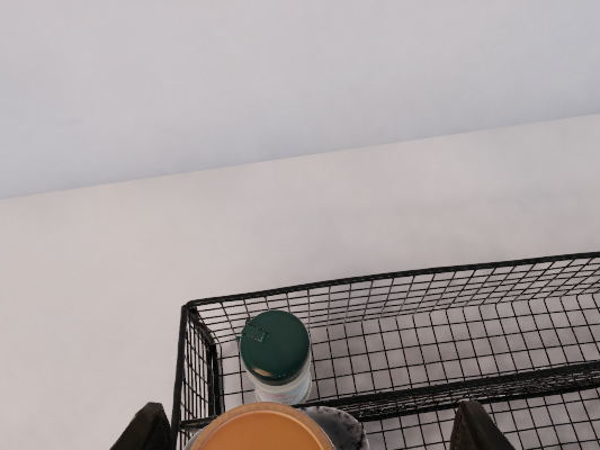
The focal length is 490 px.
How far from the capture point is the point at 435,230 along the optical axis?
44.5 centimetres

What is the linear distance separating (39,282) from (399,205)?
1.056ft

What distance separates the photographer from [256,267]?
16.89 inches

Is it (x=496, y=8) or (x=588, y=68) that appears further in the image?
(x=588, y=68)

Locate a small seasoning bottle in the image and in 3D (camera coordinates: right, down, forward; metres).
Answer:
(281, 367), at (-0.009, 0.070, 0.243)

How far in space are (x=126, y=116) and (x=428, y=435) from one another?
0.34 meters

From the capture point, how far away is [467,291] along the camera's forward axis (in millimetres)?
415

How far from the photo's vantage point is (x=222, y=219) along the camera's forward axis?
1.485 feet

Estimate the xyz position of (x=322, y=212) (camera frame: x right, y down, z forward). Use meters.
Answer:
(0.021, -0.012, 0.456)

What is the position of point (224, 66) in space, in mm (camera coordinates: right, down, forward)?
(-57, -120, 375)

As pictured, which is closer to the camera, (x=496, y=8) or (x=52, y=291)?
(x=496, y=8)

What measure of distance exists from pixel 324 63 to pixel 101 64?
0.540 feet

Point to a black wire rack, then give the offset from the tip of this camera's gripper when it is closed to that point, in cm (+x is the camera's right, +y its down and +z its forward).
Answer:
(599, 365), offset (14.0, 1.2, 9.5)

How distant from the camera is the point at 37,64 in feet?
1.14

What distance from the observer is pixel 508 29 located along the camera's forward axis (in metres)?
0.39

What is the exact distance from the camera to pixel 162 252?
0.44 metres

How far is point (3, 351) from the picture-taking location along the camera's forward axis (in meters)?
0.40

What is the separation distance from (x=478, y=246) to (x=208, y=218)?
246 mm

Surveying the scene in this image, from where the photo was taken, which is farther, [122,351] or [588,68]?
[588,68]
